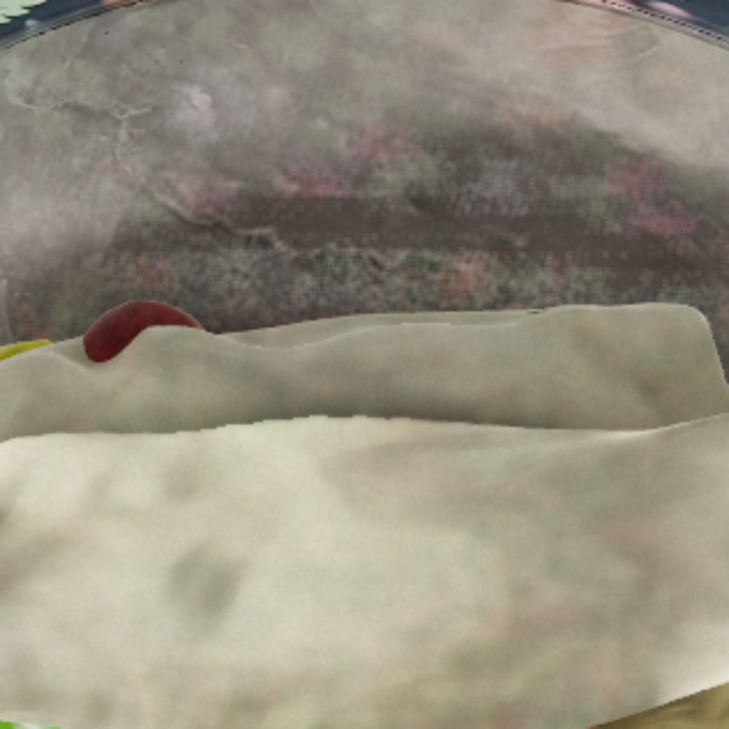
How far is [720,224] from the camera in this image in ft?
0.606

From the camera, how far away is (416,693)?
64 millimetres

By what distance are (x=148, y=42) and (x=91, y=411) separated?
205mm

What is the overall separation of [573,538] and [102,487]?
77 millimetres

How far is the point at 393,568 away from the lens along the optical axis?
0.206 feet

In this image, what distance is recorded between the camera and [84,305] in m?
0.195

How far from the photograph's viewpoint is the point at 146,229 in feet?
0.648

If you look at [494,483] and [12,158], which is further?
[12,158]

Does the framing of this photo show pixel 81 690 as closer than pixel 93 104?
Yes

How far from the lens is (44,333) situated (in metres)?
0.195

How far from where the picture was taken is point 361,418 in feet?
0.281

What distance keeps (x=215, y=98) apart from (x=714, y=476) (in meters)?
0.226

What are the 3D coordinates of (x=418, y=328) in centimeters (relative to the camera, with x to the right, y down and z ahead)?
(1.1, -0.8, 11.1)

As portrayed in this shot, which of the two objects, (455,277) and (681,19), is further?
(681,19)

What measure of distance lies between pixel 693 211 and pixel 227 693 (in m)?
0.231

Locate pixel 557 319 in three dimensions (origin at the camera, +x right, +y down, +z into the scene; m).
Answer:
(0.046, -0.012, 0.120)

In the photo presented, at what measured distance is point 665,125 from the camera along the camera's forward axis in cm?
19.2
